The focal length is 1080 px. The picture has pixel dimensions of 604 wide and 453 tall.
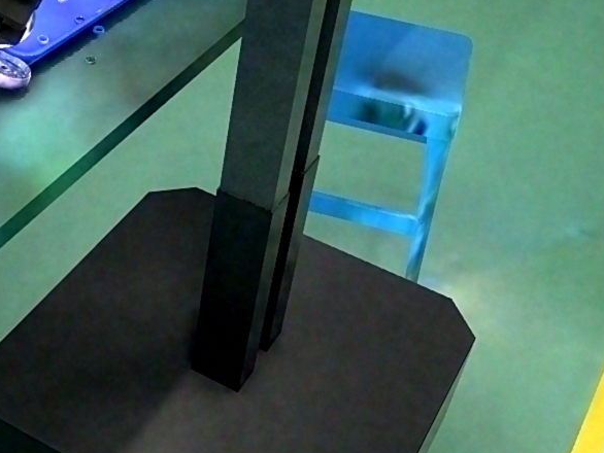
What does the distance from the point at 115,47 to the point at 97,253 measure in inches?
20.63

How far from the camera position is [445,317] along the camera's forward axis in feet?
5.81

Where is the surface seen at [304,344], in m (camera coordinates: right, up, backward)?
(0.003, -0.181, -1.674)

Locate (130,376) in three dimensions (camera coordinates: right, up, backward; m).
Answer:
(-0.251, -0.220, -1.566)

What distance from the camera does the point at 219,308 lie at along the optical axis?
58.84 inches

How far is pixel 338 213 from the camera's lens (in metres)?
2.04

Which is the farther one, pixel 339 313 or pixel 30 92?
pixel 339 313

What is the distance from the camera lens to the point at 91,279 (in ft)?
5.57

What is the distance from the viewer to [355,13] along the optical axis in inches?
82.58

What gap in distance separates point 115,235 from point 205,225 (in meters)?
0.16

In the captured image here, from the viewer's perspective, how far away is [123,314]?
1.65m

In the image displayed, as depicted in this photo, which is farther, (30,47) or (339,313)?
(339,313)

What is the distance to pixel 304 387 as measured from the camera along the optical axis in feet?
5.28

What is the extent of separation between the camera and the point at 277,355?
1647mm

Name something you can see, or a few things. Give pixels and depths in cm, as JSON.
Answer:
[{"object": "blue stool", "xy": [389, 78], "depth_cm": 194.3}]

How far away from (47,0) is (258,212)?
14.93 inches

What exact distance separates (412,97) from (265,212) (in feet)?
2.09

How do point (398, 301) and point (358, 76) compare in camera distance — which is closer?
point (398, 301)
